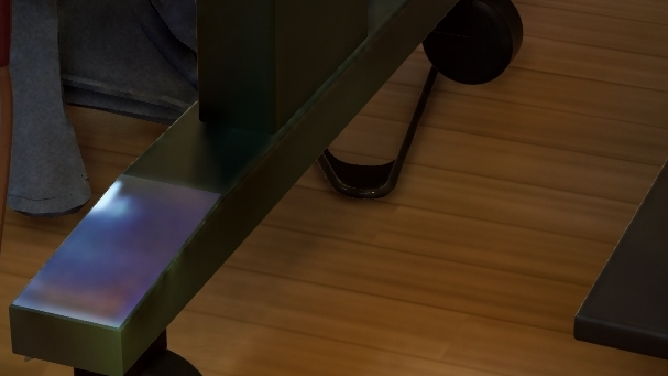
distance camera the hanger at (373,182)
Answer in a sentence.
Measured from the camera, the hanger at (373,182) is 1.54 metres away.
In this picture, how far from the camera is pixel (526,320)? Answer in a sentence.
In camera coordinates, pixel (526,320) has a depth of 1.39 metres.
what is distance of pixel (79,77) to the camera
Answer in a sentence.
From where the picture was taken, pixel (79,77) is about 1.56 metres away.
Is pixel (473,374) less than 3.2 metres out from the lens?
yes
